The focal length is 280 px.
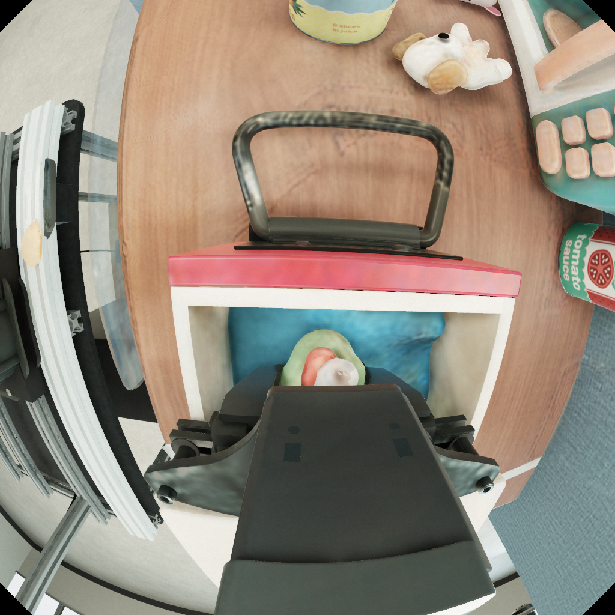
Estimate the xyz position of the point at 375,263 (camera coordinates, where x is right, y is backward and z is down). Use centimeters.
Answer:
(1.8, -7.5, -1.2)

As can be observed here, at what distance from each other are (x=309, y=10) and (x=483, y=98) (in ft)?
0.41

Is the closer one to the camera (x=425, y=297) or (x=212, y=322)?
(x=425, y=297)

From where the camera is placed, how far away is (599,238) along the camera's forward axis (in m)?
0.12

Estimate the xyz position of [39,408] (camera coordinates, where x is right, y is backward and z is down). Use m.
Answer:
(-0.283, -0.192, 0.106)

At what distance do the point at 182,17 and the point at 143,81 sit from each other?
0.06 metres

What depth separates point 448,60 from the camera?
0.316 feet

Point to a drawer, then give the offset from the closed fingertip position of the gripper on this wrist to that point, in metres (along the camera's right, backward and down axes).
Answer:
(256, 278), offset (-0.020, 0.048, -0.041)

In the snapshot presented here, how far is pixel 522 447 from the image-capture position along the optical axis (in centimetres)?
21.0

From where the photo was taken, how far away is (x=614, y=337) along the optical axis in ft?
0.48

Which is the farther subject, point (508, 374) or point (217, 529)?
point (508, 374)

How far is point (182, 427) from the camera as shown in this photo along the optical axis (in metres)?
0.08

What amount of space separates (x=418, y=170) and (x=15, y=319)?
0.31m

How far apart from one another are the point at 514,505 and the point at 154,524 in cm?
49.0

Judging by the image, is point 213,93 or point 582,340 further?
point 582,340

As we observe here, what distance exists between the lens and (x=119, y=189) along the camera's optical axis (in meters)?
0.14

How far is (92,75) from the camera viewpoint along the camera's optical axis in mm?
594

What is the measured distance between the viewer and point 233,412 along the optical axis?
7.6cm
